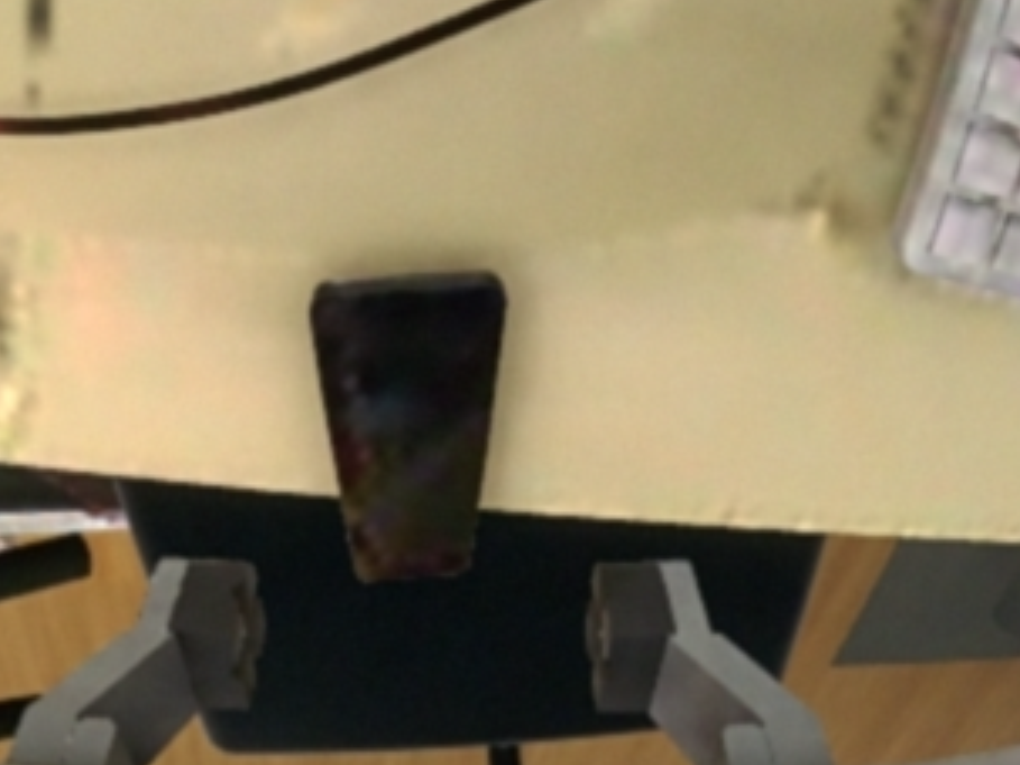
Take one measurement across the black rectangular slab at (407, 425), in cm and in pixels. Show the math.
Physical size: about 3.6 cm
Edge pixels: (327, 432), (490, 418)
Apparent size = sqrt((490 - 327)^2 + (432 - 418)^2) = 164 px
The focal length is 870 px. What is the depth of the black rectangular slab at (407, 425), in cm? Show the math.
Distance = focal length * physical size / apparent size = 870 * 3.6 / 164 = 19.1 cm
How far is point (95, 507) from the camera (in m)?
1.09
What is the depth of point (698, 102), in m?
0.17
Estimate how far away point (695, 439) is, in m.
0.21
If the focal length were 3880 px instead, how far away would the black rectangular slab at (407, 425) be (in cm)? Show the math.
Distance = focal length * physical size / apparent size = 3880 * 3.6 / 164 = 85.2 cm
